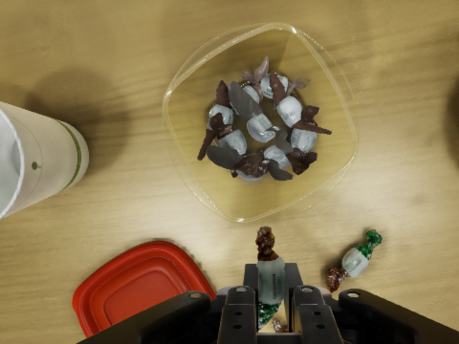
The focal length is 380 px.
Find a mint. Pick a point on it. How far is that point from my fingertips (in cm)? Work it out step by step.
Where the fingertips would meet: at (271, 282), depth: about 20.5 cm
Mint: at (293, 115), depth: about 29.2 cm
Ahead = object depth - fingertip depth = 29.2 - 20.5 = 8.7 cm
Right of the fingertips: about 2.0 cm
Down from the fingertips: about -10.4 cm
Distance = sqrt(ahead^2 + right^2 + down^2) = sqrt(8.7^2 + 2.0^2 + (-10.4)^2) = 13.7 cm
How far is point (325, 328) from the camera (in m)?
0.120
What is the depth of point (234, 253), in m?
0.321
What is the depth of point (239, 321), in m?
0.124
